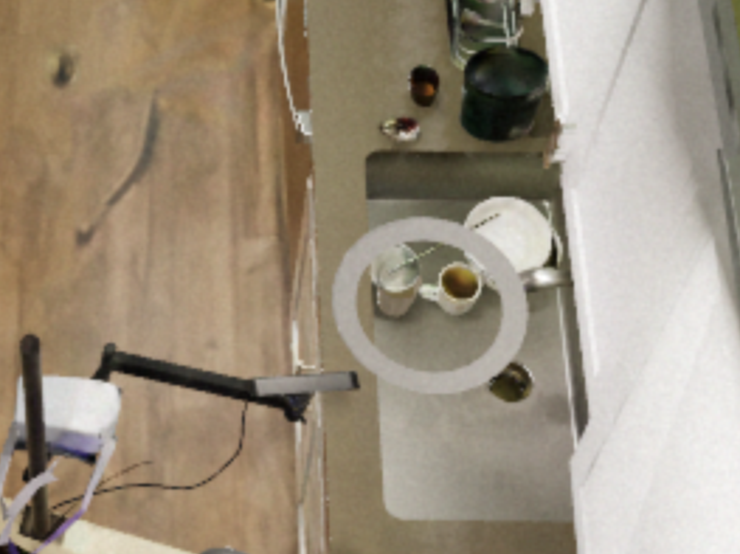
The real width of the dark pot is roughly 0.5 feet.
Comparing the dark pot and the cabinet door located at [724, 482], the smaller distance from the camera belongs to the cabinet door.
